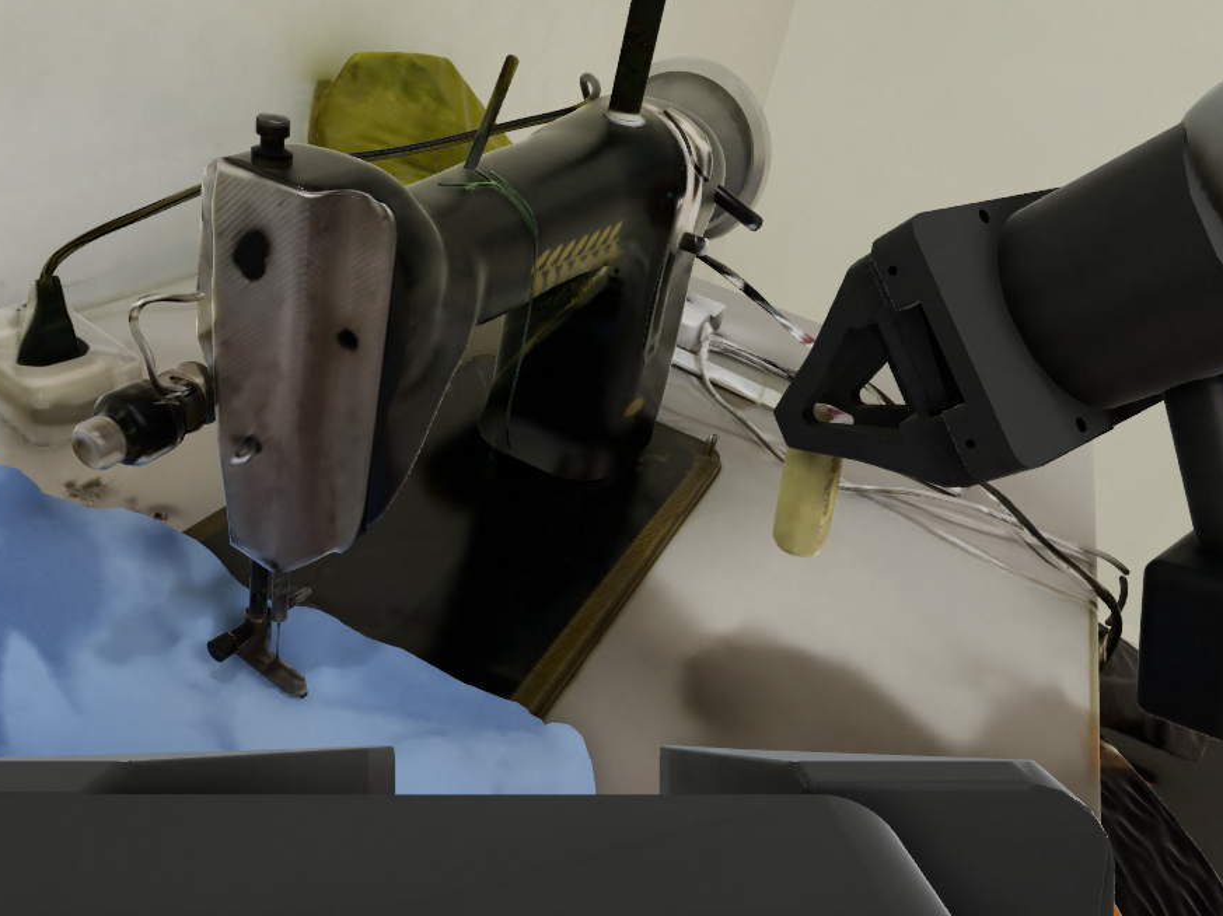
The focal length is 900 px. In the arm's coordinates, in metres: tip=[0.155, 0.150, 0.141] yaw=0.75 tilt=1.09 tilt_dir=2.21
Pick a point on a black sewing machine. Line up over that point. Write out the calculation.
Black sewing machine: at (559, 504)
Where the gripper would land: below the image
Gap right in the image ≈ 0.028 m
Gap up in the image ≈ 0.297 m
Image right, in the arm's axes = (cos(yaw), sin(yaw)) = (cos(0.75), sin(0.75)) = (0.732, 0.682)
Image up, in the arm's axes = (-sin(yaw), cos(yaw)) = (-0.682, 0.732)
Move = gap right × image right + gap up × image up = 0.028 × (0.732, 0.682) + 0.297 × (-0.682, 0.732) = (-0.182, 0.236) m
New position = tip + move = (0.155, 0.150) + (-0.182, 0.236) = (-0.027, 0.386) m
Distance to move = √((-0.182)² + 0.236²) = 0.298 m
Already lined up (within 0.02 m)? 0.298 ≥ 0.02, so no
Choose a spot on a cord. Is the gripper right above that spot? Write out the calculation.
Cord: at (97, 234)
Where the gripper would land: below the image
Gap right in the image ≈ -0.206 m
Gap up in the image ≈ 0.313 m
Image right, in the arm's axes = (cos(yaw), sin(yaw)) = (cos(0.75), sin(0.75)) = (0.732, 0.682)
Image up, in the arm's axes = (-sin(yaw), cos(yaw)) = (-0.682, 0.732)
Move = gap right × image right + gap up × image up = -0.206 × (0.732, 0.682) + 0.313 × (-0.682, 0.732) = (-0.364, 0.089) m
New position = tip + move = (0.155, 0.150) + (-0.364, 0.089) = (-0.209, 0.239) m
Distance to move = √((-0.364)² + 0.089²) = 0.375 m
Lined up (within 0.02 m)? 0.375 ≥ 0.02, so no
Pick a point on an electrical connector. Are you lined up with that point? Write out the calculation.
Electrical connector: at (49, 359)
Where the gripper would land: below the image
Gap right in the image ≈ -0.233 m
Gap up in the image ≈ 0.313 m
Image right, in the arm's axes = (cos(yaw), sin(yaw)) = (cos(0.75), sin(0.75)) = (0.732, 0.682)
Image up, in the arm's axes = (-sin(yaw), cos(yaw)) = (-0.682, 0.732)
Move = gap right × image right + gap up × image up = -0.233 × (0.732, 0.682) + 0.313 × (-0.682, 0.732) = (-0.384, 0.070) m
New position = tip + move = (0.155, 0.150) + (-0.384, 0.070) = (-0.229, 0.220) m
Distance to move = √((-0.384)² + 0.070²) = 0.390 m
Lined up (within 0.02 m)? 0.390 ≥ 0.02, so no
